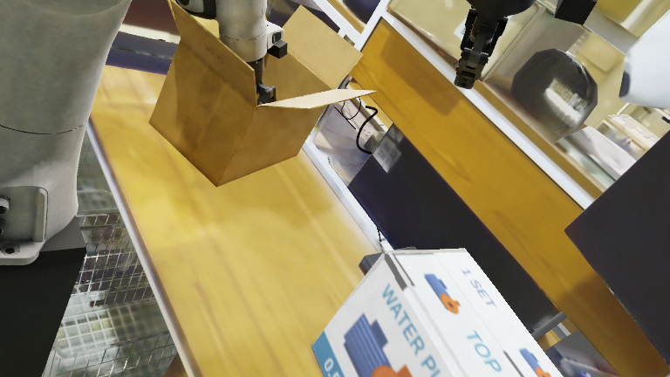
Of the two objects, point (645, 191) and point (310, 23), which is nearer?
point (645, 191)

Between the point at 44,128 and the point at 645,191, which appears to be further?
the point at 645,191

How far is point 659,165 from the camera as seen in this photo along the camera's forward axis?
640mm

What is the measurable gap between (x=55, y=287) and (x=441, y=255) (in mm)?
539

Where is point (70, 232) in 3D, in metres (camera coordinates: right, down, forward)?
(-0.296, 0.049, 0.540)

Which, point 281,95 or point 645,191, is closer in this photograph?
point 645,191

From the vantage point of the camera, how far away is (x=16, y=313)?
1.895ft

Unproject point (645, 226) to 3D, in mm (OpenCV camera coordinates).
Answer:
(408, 50, 636)

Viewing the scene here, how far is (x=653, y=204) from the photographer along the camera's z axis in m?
0.63

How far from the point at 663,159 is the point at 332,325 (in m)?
0.53

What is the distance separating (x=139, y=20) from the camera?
114.4 centimetres

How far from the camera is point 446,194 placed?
1.05 metres

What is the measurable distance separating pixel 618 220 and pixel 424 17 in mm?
530

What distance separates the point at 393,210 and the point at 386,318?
0.49 metres

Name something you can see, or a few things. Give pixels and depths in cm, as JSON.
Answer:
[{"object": "brown cardboard box", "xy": [206, 133], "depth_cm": 98.2}]

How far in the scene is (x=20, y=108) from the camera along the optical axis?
1.363 feet

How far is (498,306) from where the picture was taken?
2.406 feet

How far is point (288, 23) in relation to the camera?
120.0 cm
